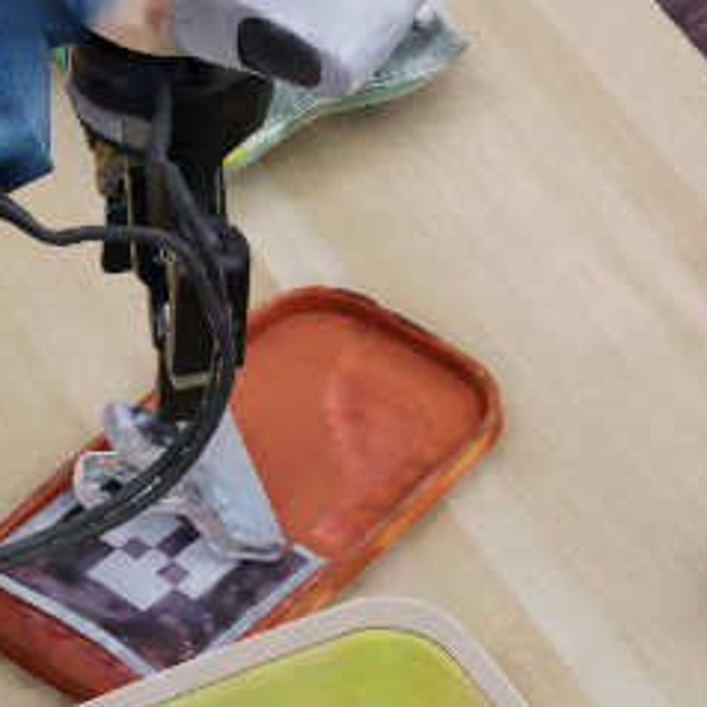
Please tell me the depth of point (161, 78) as seen from the camera. (Unit: centimetres) A rough figure will do. Tell me briefly.

Around 159 cm.

So how far is point (337, 277) from point (161, 78)? (Unit: centimetres) A rough figure will do. Tell me briefly.

Just about 31 cm.

Estimate the distance that separates point (503, 319) and point (604, 271). (Unit: centimetres) A rough figure will do. Tell me briefly.

approx 5 cm

What's the z-distance of point (619, 34) from the camera? (Unit: centimetres) A rough figure will do. Answer in a sentence.

Point (619, 34) sits about 201 cm away.

If I'm looking through this camera, how far away is point (277, 173)? (Unit: centimetres) A rough figure will do. Tell me briefly.

Somewhere near 193 cm.

Quick sanity check: point (337, 277) more than 80 cm out from the camera?

yes

